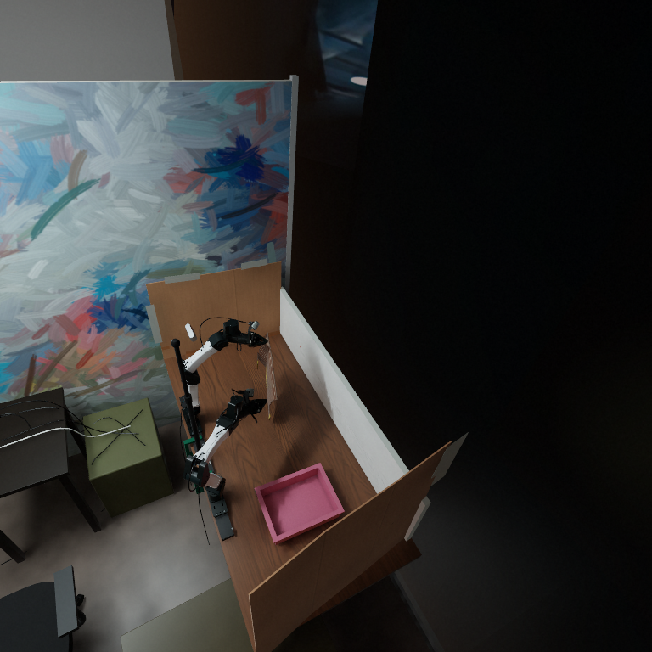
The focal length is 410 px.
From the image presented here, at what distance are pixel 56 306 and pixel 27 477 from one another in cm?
88.0

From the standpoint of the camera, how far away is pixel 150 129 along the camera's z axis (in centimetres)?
190.1

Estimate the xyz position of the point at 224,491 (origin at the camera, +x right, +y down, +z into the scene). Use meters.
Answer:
(-0.521, 0.852, 2.119)

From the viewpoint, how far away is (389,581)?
2.55 m

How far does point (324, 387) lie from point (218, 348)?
72.9 centimetres

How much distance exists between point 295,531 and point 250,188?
1.79m

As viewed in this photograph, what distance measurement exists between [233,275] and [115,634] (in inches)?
82.40

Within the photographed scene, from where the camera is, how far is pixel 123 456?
2468mm

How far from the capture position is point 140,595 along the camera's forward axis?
7.791 feet

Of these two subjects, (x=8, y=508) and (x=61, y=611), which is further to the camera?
(x=8, y=508)

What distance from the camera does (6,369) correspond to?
2.32 metres

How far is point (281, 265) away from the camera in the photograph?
108.44 inches

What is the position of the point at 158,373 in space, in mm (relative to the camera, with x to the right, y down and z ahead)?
(-1158, 325, 2850)

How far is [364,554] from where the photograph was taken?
1714 millimetres

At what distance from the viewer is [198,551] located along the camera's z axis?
2575 millimetres

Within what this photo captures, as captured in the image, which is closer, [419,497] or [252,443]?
[419,497]

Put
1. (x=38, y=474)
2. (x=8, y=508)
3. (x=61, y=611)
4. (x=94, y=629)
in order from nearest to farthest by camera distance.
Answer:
(x=61, y=611)
(x=38, y=474)
(x=94, y=629)
(x=8, y=508)

